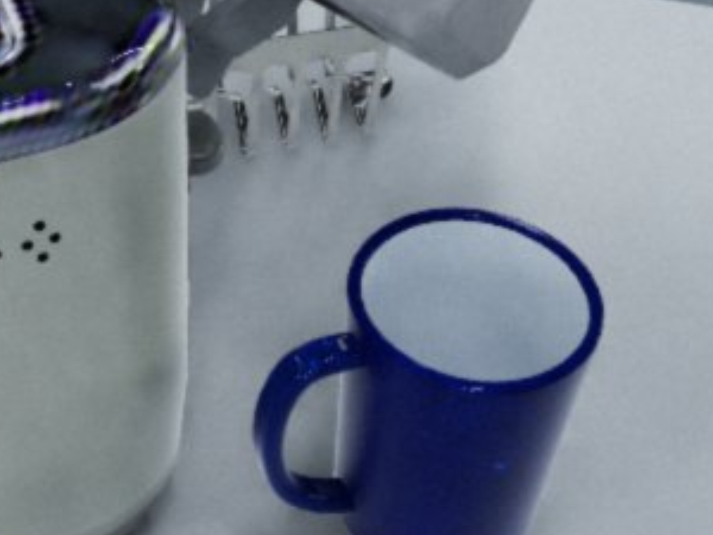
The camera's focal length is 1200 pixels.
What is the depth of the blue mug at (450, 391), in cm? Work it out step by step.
True size ≈ 8.0 cm
Edges: (311, 340), (563, 434)
Size in the image = √((563 − 311)² + (434 − 340)²) = 269 px
Depth = focal length × true size / size in the image = 1200 × 8.0 / 269 = 35.7 cm
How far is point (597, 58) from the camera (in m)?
0.626
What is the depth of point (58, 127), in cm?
25.4
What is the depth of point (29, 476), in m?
0.322
